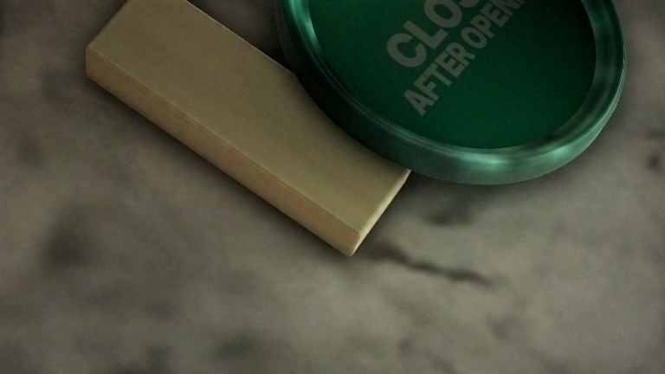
Could you work out the distance between the spot at <235, 328> and the wooden block @ <145, 59>? Tell me briefly.
From the spot at <235, 328> to the wooden block @ <145, 59> it is 6.4 centimeters.
How far off is the wooden block @ <145, 59> from whoever took this picture? Tell me briefly.
The range from the camera to the wooden block @ <145, 59> is 31.1 centimeters.
Depth of the spot at <248, 359> from the viewer? Tell me briefly.
Along the camera's viewing axis, the spot at <248, 359> is 30.3 centimeters out.
What's the camera depth reading for the spot at <118, 359>? Tell me briefly.
From the lens, the spot at <118, 359> is about 29.8 centimeters away.
